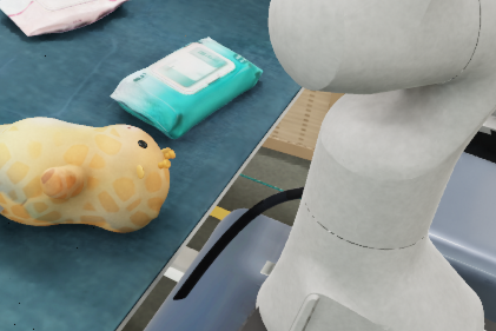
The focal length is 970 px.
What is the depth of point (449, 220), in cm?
103.7
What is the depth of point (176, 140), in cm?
115.1
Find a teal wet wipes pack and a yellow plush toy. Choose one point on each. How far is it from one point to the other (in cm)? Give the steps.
Teal wet wipes pack: at (182, 99), depth ≈ 115.0 cm
Yellow plush toy: at (77, 177), depth ≈ 93.7 cm
Gap in the image plane ≈ 13.3 cm
Depth gap = 115.0 − 93.7 = 21.3 cm
Straight-line distance = √(gap in the image plane² + depth gap²) = √(13.3² + 21.3²) = 25.1 cm
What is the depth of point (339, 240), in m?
0.797
